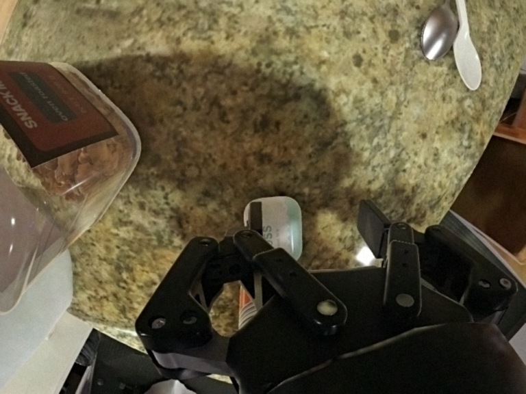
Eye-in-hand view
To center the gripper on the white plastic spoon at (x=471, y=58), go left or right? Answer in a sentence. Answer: From the hand's current position, the white plastic spoon at (x=471, y=58) is to the right.
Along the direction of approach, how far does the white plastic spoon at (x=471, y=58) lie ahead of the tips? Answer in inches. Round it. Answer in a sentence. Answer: For the fingertips to be even with the white plastic spoon at (x=471, y=58), the arm must advance 2 in.
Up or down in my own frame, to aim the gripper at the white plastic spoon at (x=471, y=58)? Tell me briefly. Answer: Go up.
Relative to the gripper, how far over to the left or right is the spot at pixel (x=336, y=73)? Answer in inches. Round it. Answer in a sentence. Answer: The sideways correction needed to align the end effector with the spot at pixel (x=336, y=73) is 1 in to the right.
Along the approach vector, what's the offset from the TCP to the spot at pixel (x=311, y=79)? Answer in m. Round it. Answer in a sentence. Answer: Moving straight along its axis, the tool tip reaches the level of the spot at pixel (x=311, y=79) after 0.05 m.
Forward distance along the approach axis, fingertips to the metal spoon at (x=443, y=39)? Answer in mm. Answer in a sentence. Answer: The metal spoon at (x=443, y=39) lies ahead of the gripper tips, along the gripper axis, by 38 mm.
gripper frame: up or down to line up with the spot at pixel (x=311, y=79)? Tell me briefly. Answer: Go up.
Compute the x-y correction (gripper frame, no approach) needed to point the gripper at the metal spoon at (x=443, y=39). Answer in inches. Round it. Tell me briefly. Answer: Go 5 in to the right and 5 in up.
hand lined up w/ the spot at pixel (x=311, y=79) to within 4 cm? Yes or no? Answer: No.
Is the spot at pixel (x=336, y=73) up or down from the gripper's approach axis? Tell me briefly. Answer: Move the gripper up.
